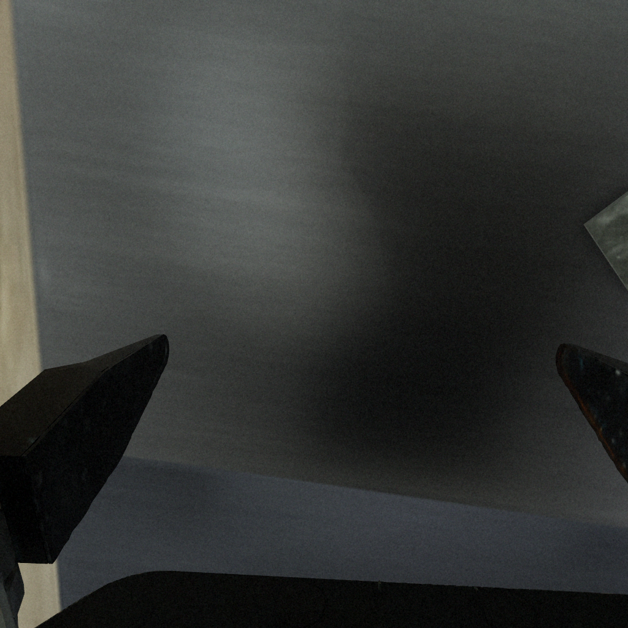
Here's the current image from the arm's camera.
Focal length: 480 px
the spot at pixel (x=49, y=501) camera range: 74 millimeters
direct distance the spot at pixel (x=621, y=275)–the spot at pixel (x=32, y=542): 243 millimeters
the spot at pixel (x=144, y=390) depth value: 111 millimeters
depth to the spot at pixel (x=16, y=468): 69 millimeters
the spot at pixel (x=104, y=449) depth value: 92 millimeters
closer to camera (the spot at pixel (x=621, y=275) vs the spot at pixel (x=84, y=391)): The spot at pixel (x=84, y=391)
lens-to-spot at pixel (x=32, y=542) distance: 74 millimeters
